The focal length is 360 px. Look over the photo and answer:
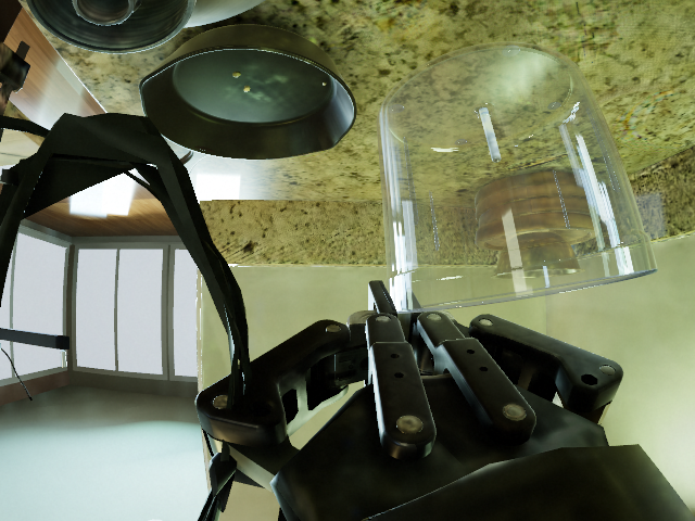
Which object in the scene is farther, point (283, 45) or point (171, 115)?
point (171, 115)

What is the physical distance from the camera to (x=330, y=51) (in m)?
0.216

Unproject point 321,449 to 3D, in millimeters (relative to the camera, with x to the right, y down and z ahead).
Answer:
(-6, 41, 71)

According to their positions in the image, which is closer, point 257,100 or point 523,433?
point 523,433

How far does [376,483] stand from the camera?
62 mm

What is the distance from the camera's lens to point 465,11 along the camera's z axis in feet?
0.562

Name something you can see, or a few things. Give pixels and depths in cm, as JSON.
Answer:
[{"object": "small black frying pan", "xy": [299, 94], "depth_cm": 26.1}, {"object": "clear container", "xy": [508, 166], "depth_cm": 11.0}]

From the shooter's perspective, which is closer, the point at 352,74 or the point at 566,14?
the point at 566,14

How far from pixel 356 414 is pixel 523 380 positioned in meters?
0.064

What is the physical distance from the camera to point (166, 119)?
24.8 centimetres

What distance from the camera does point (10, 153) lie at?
36.9 cm

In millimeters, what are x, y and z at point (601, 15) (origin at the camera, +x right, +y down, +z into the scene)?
(158, -152, 148)

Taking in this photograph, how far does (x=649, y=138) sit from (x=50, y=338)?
3.107ft

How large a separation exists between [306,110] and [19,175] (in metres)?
0.257

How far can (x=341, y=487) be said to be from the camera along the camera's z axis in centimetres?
6.1

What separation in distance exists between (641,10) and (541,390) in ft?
0.760

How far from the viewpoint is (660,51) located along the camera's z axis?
0.159m

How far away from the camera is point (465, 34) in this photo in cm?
19.2
